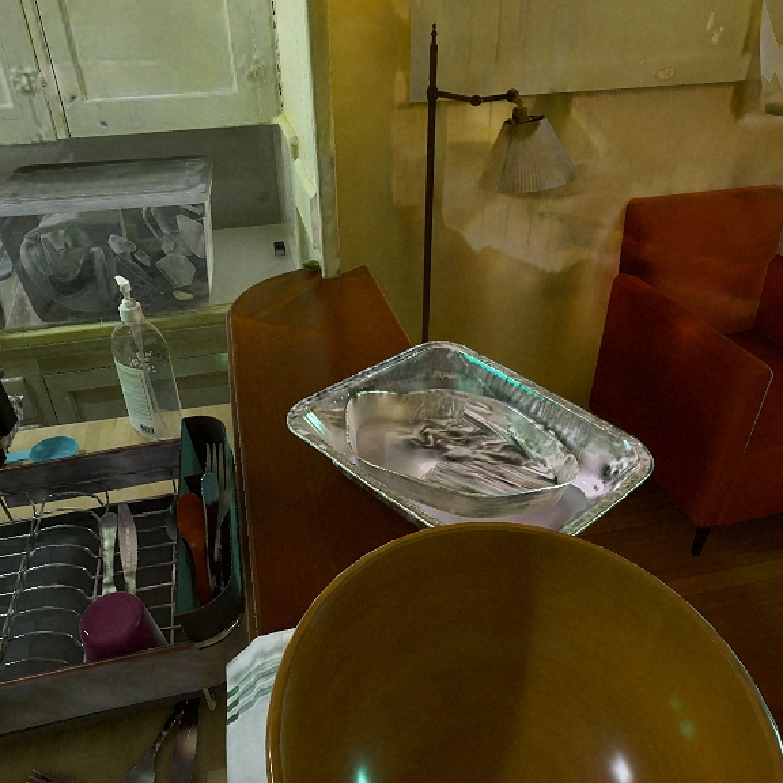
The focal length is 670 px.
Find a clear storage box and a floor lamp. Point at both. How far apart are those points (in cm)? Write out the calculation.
Clear storage box: pixel (148, 249), depth ≈ 135.7 cm
Floor lamp: pixel (533, 161), depth ≈ 172.0 cm
Offset in the image plane ≈ 92.6 cm
Depth offset = 172.0 - 135.7 = 36.3 cm
Total distance = √(offset in the image plane² + depth offset²) = √(92.6² + 36.3²) = 99.5 cm
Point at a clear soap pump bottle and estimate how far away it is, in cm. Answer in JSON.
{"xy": [147, 393], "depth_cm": 98.9}
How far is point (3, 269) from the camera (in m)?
1.35
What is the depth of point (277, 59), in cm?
144.1
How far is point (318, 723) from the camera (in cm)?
43.2
